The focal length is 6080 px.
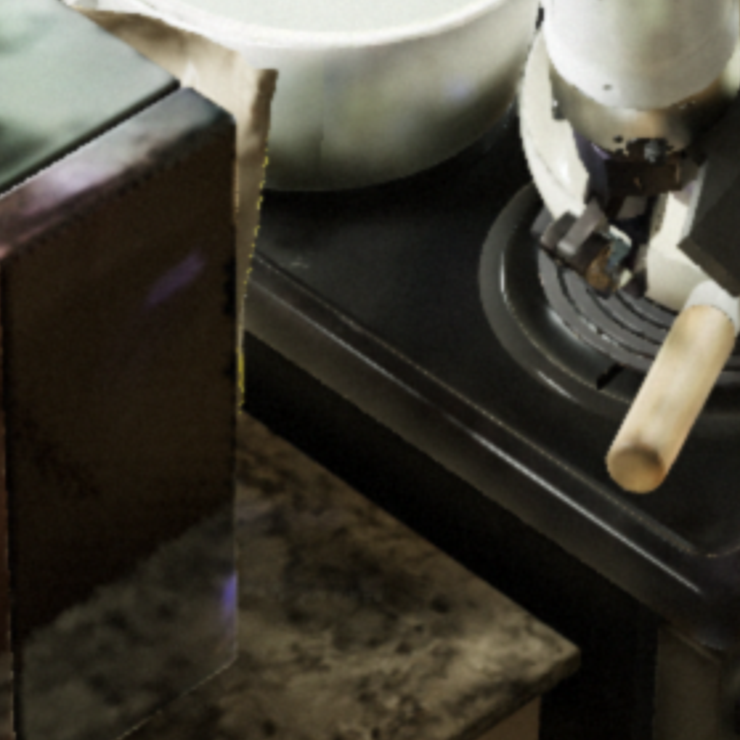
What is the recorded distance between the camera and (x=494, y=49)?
2.989 meters

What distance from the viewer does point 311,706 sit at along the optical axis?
9.349 feet

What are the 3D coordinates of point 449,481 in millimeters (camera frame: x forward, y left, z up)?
(2923, -38, -54)

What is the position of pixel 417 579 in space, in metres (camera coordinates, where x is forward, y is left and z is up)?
(2.915, -0.023, -0.100)

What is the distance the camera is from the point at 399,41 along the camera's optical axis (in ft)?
9.612

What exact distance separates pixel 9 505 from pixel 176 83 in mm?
197

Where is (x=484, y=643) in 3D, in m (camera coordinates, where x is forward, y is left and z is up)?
(2.883, -0.054, -0.129)

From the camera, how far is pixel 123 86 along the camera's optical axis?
8.671 ft

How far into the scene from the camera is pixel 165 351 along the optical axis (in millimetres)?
2678

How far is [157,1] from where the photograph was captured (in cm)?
294.3

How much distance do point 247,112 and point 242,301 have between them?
129 millimetres

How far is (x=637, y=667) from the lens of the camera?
113.56 inches

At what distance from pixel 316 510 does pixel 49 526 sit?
0.964 ft

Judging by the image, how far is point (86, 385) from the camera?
8.683ft

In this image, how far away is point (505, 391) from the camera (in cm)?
292.4
